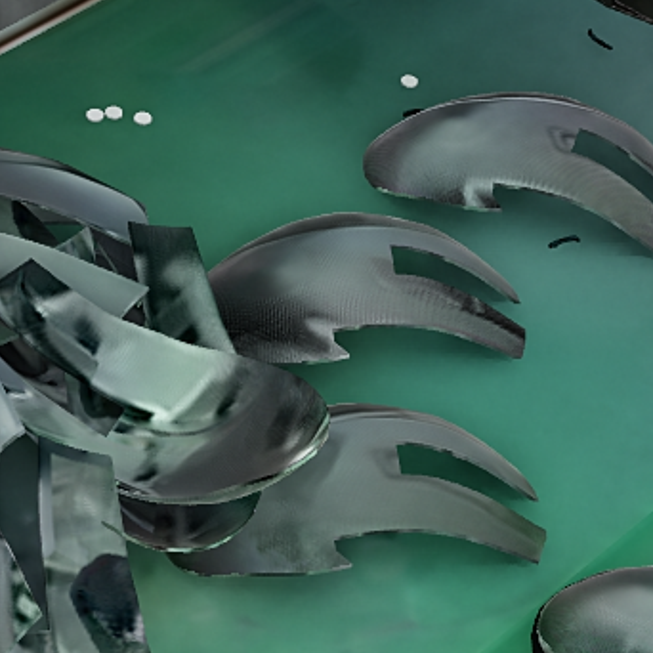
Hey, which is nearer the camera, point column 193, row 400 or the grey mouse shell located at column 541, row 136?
That would be point column 193, row 400.
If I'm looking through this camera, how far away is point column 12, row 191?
Depth: 80.9 centimetres.
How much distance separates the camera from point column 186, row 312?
About 81.0 centimetres.
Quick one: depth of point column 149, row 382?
Estimated at 78.5 centimetres.
